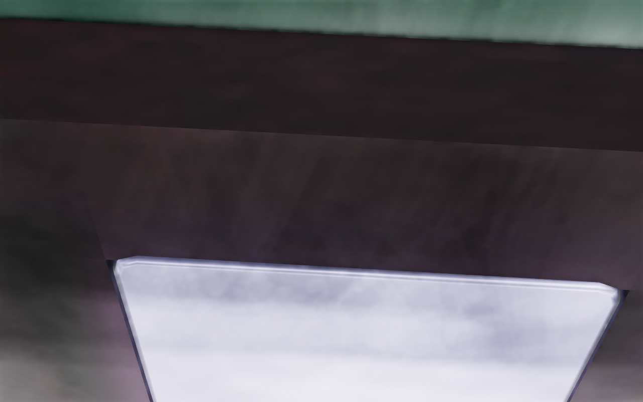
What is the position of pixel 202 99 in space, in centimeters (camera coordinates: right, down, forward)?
(-1.5, -1.3, 9.5)

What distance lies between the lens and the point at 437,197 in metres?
0.097

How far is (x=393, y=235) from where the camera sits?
103 mm

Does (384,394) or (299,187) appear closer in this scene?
(299,187)

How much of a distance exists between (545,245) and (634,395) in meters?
0.046

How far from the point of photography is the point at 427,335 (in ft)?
0.392

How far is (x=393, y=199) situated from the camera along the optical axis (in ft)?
0.322

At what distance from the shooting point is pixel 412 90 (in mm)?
96

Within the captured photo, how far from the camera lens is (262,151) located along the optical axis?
9.3 centimetres

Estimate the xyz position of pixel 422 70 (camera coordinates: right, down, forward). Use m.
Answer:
(0.013, -0.017, 0.099)

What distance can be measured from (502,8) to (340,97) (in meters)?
0.025

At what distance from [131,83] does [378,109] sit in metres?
0.031

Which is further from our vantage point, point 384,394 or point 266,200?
point 384,394

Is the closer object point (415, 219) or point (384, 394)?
point (415, 219)

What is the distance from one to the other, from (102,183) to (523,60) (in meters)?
0.058

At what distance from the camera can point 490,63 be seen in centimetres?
10.0

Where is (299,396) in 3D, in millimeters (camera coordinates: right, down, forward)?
(-4, 35, 137)

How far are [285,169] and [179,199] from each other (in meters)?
0.016

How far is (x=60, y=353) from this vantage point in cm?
13.2

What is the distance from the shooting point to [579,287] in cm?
10.8

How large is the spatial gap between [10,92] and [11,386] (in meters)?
0.070
